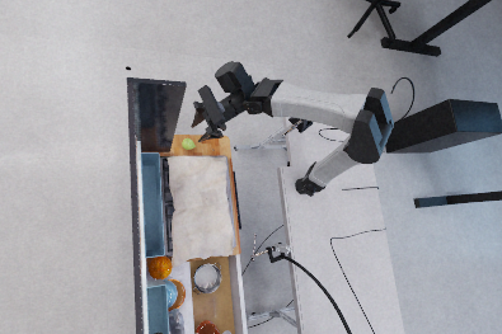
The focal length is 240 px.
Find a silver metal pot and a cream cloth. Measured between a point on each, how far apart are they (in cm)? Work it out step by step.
Silver metal pot: pixel (207, 273), depth ≈ 82.3 cm
Cream cloth: pixel (193, 212), depth ≈ 70.4 cm
Difference across the image ≈ 22.7 cm
Depth difference = 82.3 - 70.4 = 11.9 cm
Straight-line distance = sqrt(difference across the image^2 + depth difference^2) = sqrt(22.7^2 + 11.9^2) = 25.6 cm
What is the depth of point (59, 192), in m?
1.113
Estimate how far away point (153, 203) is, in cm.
66.2
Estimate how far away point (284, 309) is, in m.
1.296
